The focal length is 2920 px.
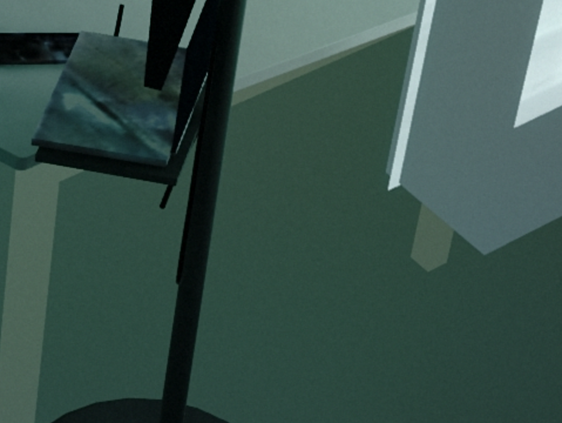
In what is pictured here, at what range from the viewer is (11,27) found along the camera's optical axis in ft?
15.84

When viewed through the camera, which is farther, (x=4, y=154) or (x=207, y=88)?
(x=4, y=154)

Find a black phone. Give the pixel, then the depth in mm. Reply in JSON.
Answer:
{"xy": [20, 49], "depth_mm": 4770}

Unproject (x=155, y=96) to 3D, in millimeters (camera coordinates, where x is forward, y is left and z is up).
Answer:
(4514, 194, 177)

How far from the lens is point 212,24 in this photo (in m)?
4.48

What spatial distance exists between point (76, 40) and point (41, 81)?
14.5cm

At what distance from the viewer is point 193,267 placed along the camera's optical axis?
15.369 ft

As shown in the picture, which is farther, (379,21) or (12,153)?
(379,21)

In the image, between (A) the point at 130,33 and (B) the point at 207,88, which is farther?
(A) the point at 130,33

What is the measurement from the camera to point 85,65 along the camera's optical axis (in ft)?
14.99

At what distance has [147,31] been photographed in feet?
15.97

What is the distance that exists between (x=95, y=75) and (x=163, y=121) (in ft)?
0.51

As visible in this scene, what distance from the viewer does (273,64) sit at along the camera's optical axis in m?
4.84

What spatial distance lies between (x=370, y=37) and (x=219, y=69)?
1.971 feet

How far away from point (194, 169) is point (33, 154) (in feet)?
1.26

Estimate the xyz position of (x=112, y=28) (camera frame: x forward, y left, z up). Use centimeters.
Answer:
(486.0, 28.1, 30.4)

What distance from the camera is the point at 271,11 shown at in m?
4.95

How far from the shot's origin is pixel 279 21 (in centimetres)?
493.3
